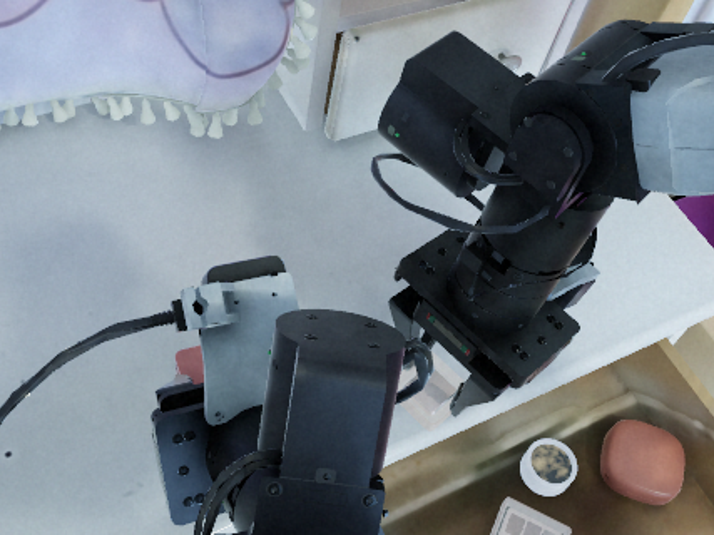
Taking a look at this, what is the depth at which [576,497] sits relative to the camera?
76.6 centimetres

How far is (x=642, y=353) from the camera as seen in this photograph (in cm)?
80.2

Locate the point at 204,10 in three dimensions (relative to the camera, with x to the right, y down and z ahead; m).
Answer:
(-0.107, -0.181, 0.629)

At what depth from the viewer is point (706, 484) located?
0.780 meters

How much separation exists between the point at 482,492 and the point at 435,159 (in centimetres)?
38.2

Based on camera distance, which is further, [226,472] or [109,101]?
[109,101]

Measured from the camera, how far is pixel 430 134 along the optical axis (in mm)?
471

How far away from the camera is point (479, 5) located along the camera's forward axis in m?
0.705

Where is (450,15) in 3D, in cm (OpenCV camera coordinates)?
(7.3, -19.7, 69.4)

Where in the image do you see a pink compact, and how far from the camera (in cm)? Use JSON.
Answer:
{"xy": [634, 473], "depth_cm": 75.8}

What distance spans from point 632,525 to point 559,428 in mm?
102

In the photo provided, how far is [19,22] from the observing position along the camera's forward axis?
2.077 feet

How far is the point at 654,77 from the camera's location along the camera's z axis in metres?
0.357

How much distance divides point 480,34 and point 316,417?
1.557ft

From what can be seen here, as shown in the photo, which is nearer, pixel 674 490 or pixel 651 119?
pixel 651 119

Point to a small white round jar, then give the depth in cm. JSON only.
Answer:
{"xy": [527, 468], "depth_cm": 75.5}

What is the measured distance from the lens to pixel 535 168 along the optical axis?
0.399 metres

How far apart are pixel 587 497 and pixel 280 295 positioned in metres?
0.434

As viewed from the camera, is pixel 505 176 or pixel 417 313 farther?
pixel 417 313
